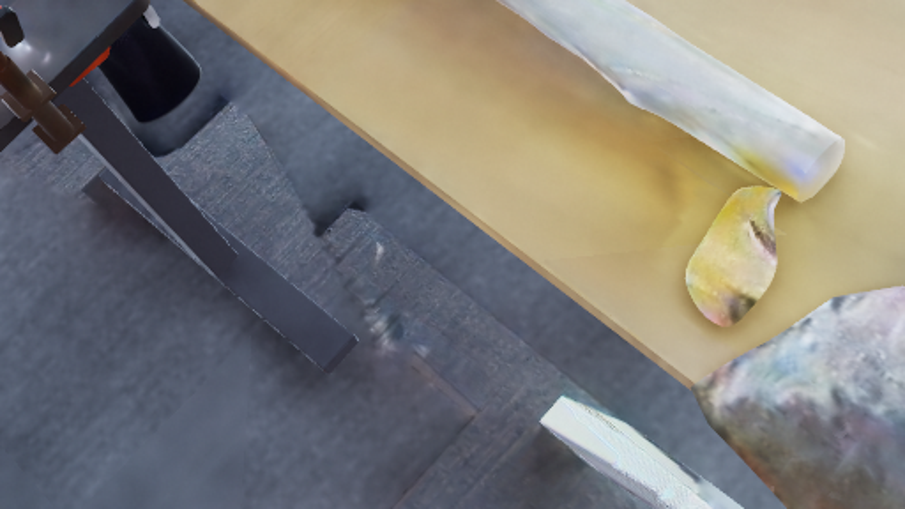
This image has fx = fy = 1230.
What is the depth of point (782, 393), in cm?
95.6
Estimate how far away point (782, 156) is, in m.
1.014
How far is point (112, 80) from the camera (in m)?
1.926
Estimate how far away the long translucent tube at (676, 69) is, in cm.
105.7
